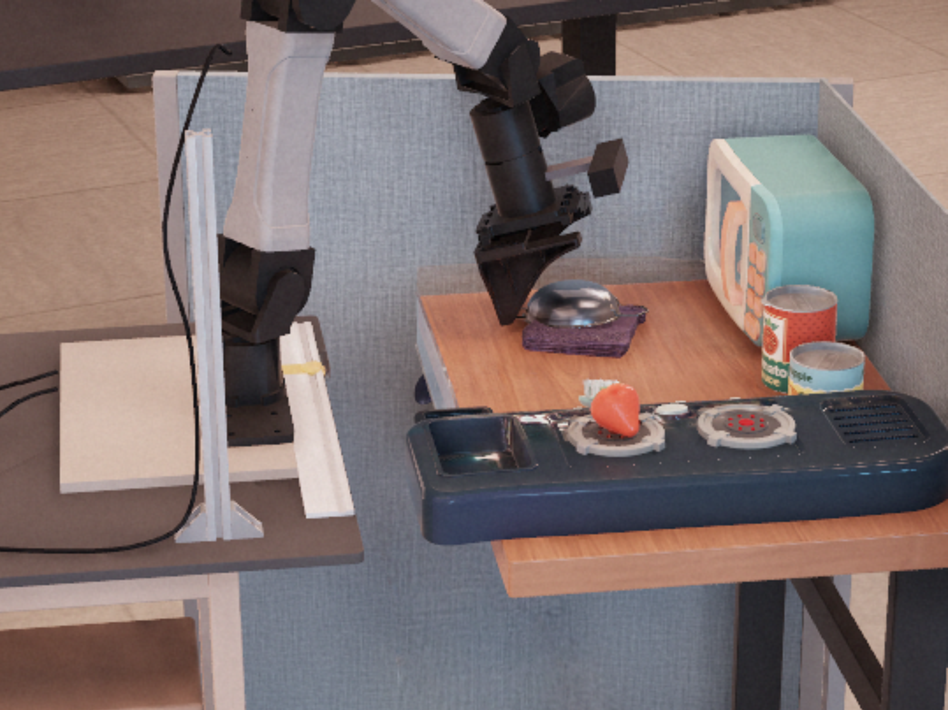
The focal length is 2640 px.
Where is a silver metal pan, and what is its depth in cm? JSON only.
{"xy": [579, 297], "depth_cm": 251.9}
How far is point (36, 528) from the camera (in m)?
2.180
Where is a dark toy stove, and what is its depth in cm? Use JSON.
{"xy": [459, 454], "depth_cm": 224.8}
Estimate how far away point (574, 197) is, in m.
2.518
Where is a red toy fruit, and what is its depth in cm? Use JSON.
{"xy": [618, 406], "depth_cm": 218.1}
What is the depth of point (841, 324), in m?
2.458
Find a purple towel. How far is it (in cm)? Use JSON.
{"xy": [616, 340], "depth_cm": 248.2}
